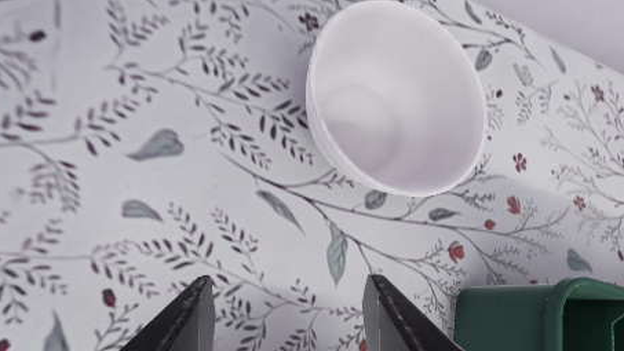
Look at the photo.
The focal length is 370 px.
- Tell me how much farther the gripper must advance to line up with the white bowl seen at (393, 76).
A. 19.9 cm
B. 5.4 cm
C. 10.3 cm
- A
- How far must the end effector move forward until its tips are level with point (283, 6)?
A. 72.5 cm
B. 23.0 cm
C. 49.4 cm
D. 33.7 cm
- B
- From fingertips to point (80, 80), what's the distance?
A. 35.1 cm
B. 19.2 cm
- B
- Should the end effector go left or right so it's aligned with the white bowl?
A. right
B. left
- A
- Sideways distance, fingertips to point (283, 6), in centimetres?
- left by 0.8 cm
